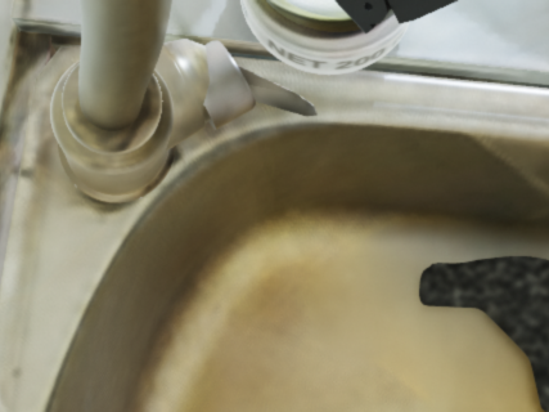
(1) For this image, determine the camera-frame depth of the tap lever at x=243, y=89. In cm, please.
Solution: 37.9 centimeters.
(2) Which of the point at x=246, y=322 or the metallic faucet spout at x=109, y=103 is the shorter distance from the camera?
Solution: The metallic faucet spout at x=109, y=103.
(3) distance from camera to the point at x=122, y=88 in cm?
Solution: 26.2 centimeters.
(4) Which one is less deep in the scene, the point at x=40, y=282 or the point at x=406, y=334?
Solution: The point at x=40, y=282.
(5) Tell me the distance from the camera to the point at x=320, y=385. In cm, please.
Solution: 59.9 centimeters.
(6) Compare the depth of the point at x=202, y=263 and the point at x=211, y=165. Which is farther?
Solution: The point at x=202, y=263.
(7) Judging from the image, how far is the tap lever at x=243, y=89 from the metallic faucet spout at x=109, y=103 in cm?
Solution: 10.6 centimeters.
